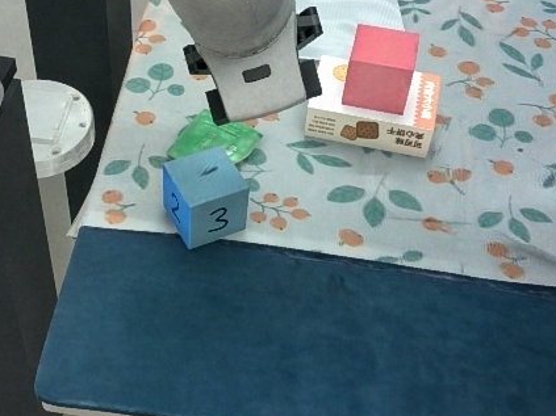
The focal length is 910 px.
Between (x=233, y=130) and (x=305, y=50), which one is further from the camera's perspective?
(x=305, y=50)

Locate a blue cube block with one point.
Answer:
(204,183)

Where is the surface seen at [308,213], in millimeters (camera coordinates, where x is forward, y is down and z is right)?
(1008, 6, 33)

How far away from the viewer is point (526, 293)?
3.151 feet

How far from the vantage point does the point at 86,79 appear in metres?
1.592

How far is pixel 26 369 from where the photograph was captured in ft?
4.505

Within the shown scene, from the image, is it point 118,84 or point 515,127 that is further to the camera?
point 118,84

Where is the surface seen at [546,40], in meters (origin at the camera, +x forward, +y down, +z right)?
(1.257, -0.224, 0.357)

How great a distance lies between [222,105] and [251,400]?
0.295 metres

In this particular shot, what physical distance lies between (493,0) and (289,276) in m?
0.586

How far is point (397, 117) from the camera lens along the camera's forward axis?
1.058 m

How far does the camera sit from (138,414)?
82.7cm

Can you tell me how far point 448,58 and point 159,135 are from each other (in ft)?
1.327

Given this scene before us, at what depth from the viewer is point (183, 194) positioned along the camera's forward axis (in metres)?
0.920

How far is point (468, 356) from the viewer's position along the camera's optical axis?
90.1 cm

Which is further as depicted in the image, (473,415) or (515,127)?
(515,127)

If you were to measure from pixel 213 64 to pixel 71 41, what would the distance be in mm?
907

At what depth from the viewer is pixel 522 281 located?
962mm

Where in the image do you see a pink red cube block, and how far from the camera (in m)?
[381,74], 1.024 m
